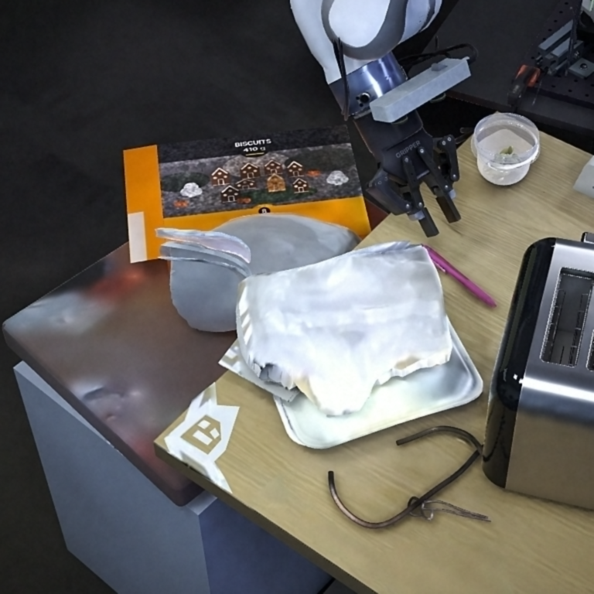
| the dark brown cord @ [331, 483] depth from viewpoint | 1.49 metres |
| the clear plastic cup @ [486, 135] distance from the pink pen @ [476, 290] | 0.26 metres |
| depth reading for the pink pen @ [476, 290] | 1.68 metres |
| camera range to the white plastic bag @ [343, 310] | 1.55 metres |
